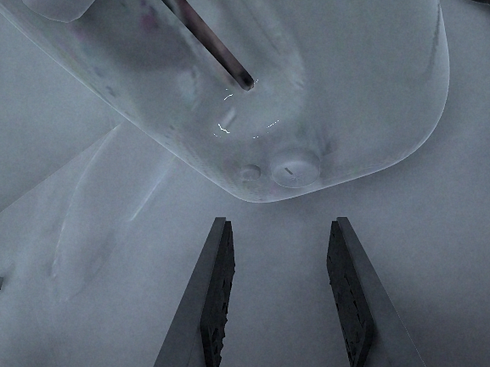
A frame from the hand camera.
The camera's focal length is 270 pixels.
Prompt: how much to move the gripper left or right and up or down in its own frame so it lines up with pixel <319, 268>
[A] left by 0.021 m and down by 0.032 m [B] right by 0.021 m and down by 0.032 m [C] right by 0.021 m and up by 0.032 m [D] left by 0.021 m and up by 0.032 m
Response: [B]

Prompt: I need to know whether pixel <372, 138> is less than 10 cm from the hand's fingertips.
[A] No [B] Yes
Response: [B]

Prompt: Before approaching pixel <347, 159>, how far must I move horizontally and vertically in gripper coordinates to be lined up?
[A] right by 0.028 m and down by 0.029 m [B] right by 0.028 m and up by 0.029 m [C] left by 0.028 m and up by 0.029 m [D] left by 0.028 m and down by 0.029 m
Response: [B]

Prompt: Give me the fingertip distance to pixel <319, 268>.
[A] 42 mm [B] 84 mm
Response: [A]

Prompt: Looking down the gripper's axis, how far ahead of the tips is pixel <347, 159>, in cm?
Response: 1.9 cm

